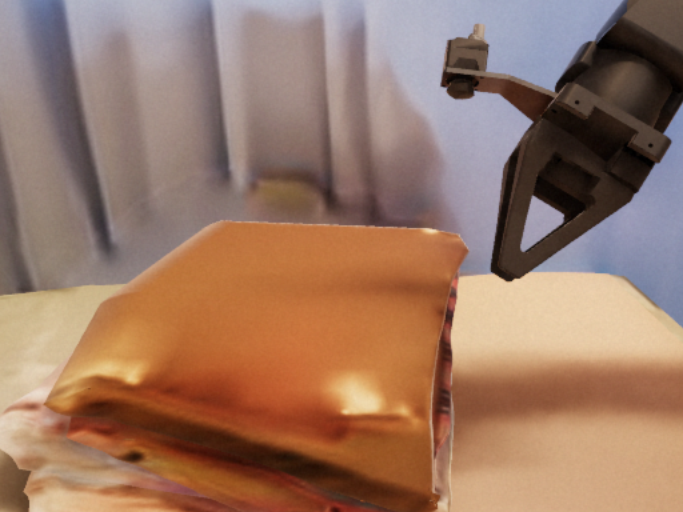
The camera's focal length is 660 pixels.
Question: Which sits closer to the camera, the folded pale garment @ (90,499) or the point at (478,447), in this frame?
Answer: folded pale garment @ (90,499)

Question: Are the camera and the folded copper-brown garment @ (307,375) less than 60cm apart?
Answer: Yes

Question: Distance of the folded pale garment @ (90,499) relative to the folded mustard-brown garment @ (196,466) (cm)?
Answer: 7.1

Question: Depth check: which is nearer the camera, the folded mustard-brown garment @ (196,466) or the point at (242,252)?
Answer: folded mustard-brown garment @ (196,466)

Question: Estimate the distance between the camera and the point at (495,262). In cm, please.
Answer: 41.1

